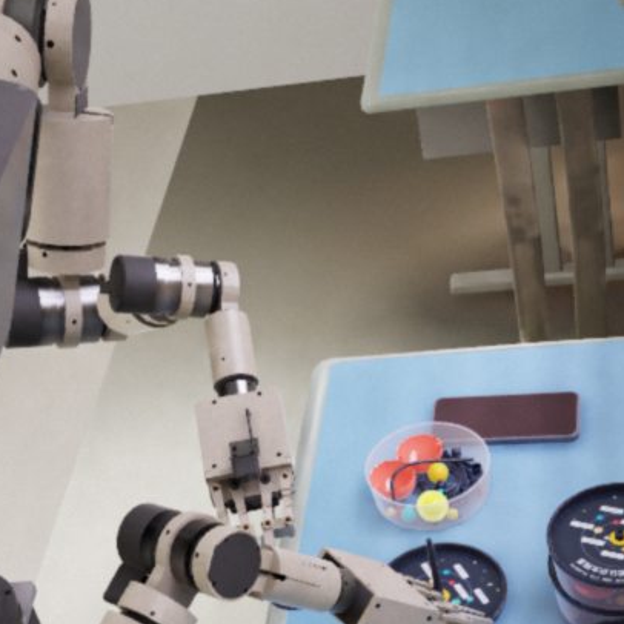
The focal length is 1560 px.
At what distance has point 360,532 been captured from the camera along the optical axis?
1561 mm

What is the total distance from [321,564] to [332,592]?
2.4cm

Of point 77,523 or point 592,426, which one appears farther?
point 77,523

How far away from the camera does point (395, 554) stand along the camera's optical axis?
1527 millimetres

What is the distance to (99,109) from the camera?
1.70 meters

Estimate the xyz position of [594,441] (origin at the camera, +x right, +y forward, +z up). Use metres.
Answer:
(0.289, 1.606, -0.133)

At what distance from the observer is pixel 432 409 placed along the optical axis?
5.560ft

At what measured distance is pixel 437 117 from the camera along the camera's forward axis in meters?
2.37

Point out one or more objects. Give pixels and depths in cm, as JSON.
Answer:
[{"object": "clear round tray", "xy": [431, 515], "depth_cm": 152.9}, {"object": "phone", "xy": [541, 411], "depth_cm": 164.5}]

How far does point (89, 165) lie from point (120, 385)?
148.6 cm

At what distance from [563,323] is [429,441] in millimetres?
1421

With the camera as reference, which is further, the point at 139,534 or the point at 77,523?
the point at 77,523

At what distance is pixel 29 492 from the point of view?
2882mm

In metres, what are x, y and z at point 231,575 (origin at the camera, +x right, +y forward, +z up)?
(-0.062, 1.188, -0.202)

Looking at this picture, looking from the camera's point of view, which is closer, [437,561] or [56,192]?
[437,561]

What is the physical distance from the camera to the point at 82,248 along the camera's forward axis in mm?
1755

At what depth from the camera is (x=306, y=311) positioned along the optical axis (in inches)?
125.39

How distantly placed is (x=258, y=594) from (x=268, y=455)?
234 millimetres
